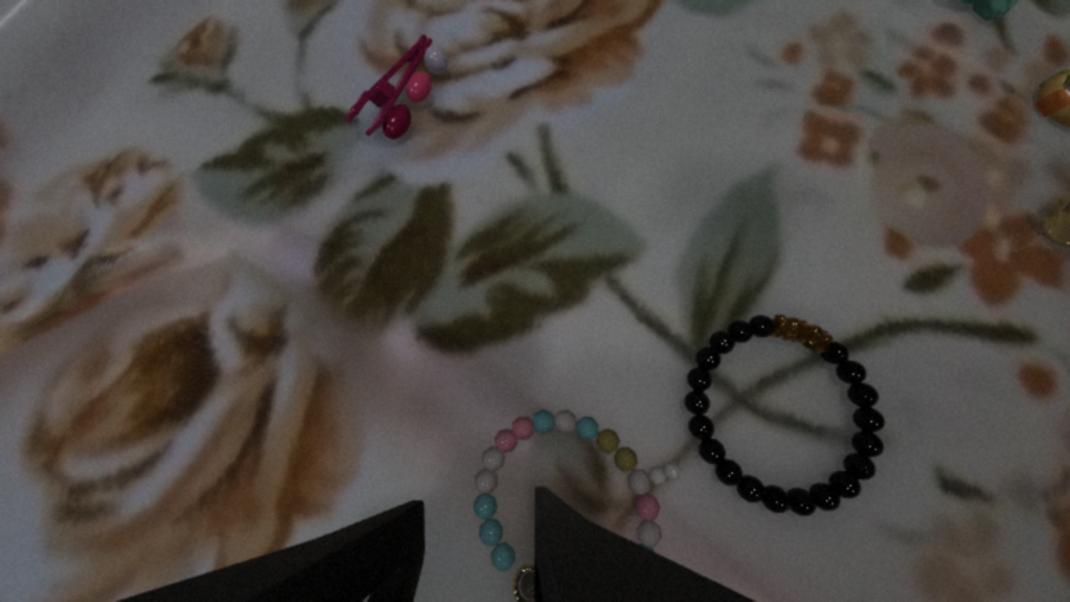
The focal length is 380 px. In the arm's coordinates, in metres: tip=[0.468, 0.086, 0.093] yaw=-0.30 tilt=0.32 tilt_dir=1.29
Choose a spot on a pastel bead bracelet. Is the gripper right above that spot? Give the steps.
Pastel bead bracelet: at (541, 424)
Going straight down, the gripper lands at: (496, 487)
Gap right in the picture ≈ 0.015 m
Gap up in the picture ≈ 0.020 m
Picture right, in the arm's axes = (cos(yaw), sin(yaw)) = (cos(-0.30), sin(-0.30)) = (0.955, -0.296)
Picture up, in the arm's axes = (-sin(yaw), cos(yaw)) = (0.296, 0.955)
Move = gap right × picture right + gap up × picture up = 0.015 × (0.955, -0.296) + 0.020 × (0.296, 0.955) = (0.020, 0.015) m
Target = tip + move = (0.468, 0.086) + (0.020, 0.015) = (0.488, 0.101) m
Length of the move = √(0.020² + 0.015²) = 0.025 m
Lined up (within 0.02 m)? 0.025 ≥ 0.02, so no
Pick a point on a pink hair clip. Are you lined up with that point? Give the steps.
Pink hair clip: at (399, 119)
Going straight down, the gripper lands at: (496, 487)
Gap right in the picture ≈ -0.041 m
Gap up in the picture ≈ 0.135 m
Picture right, in the arm's axes = (cos(yaw), sin(yaw)) = (cos(-0.30), sin(-0.30)) = (0.955, -0.296)
Picture up, in the arm's axes = (-sin(yaw), cos(yaw)) = (0.296, 0.955)
Move = gap right × picture right + gap up × picture up = -0.041 × (0.955, -0.296) + 0.135 × (0.296, 0.955) = (0.001, 0.141) m
Target = tip + move = (0.468, 0.086) + (0.001, 0.141) = (0.469, 0.227) m
Length of the move = √(0.001² + 0.141²) = 0.141 m
Lined up (within 0.02 m)? 0.141 ≥ 0.02, so no
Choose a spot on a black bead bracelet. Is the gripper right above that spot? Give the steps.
Black bead bracelet: at (812, 333)
Going straight down, the gripper lands at: (496, 487)
Gap right in the picture ≈ 0.105 m
Gap up in the picture ≈ 0.049 m
Picture right, in the arm's axes = (cos(yaw), sin(yaw)) = (cos(-0.30), sin(-0.30)) = (0.955, -0.296)
Picture up, in the arm's axes = (-sin(yaw), cos(yaw)) = (0.296, 0.955)
Move = gap right × picture right + gap up × picture up = 0.105 × (0.955, -0.296) + 0.049 × (0.296, 0.955) = (0.115, 0.016) m
Target = tip + move = (0.468, 0.086) + (0.115, 0.016) = (0.583, 0.102) m
Length of the move = √(0.115² + 0.016²) = 0.116 m
Lined up (within 0.02 m)? 0.116 ≥ 0.02, so no
